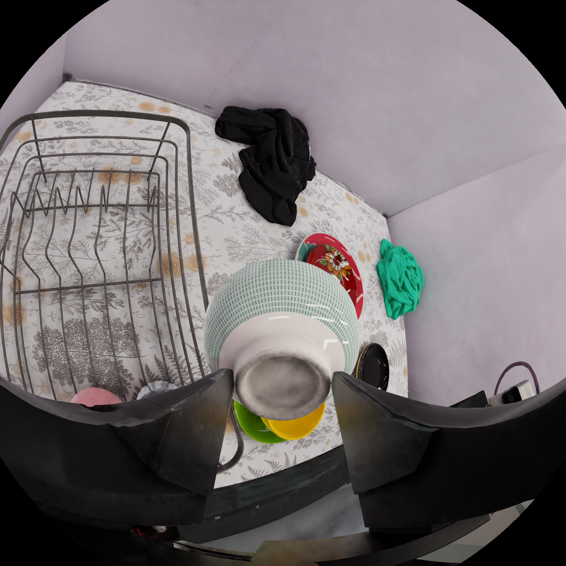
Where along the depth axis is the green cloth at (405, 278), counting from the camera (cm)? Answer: 62.5cm
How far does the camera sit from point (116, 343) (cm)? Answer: 22.4cm
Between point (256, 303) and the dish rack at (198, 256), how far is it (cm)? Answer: 11.9cm
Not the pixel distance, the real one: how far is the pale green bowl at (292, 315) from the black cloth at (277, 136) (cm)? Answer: 45.2cm
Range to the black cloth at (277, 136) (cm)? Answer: 42.1cm
